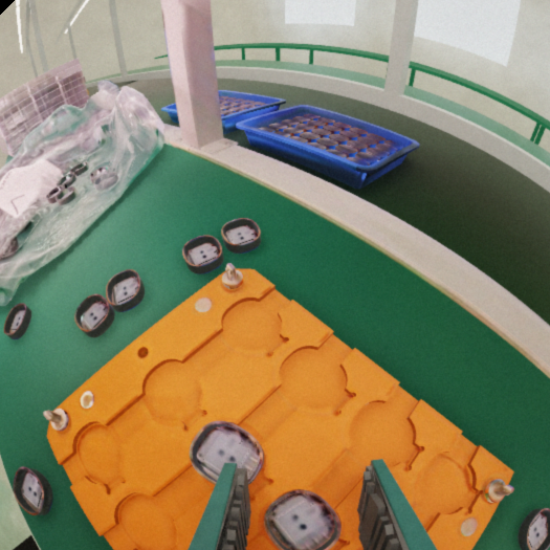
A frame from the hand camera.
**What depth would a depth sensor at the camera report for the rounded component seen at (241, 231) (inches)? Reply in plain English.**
Estimated at 7.7 in.

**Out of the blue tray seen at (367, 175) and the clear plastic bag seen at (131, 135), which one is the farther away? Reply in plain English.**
The blue tray is further away.

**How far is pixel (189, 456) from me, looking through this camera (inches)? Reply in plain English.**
I'd say 3.6 in.

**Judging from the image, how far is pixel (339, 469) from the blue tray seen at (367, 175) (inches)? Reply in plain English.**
About 11.3 in, straight-line.

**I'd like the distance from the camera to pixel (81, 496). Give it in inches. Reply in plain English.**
It's 2.9 in away.

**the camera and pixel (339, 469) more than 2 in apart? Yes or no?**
yes

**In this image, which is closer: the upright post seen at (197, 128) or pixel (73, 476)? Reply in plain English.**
Going with pixel (73, 476).

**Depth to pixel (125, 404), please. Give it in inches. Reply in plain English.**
About 4.1 in.

